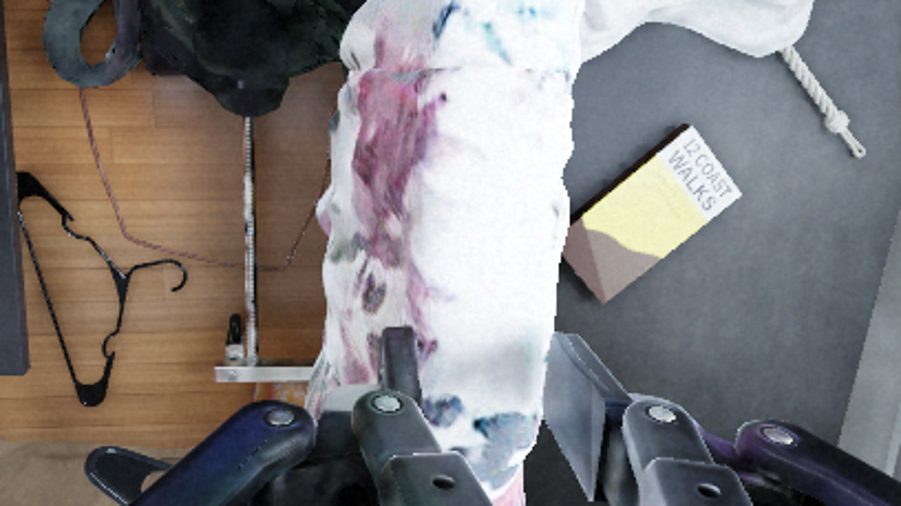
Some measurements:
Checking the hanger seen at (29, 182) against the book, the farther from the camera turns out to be the hanger.
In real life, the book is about 0.17 m long.
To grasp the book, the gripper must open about 0.09 m.
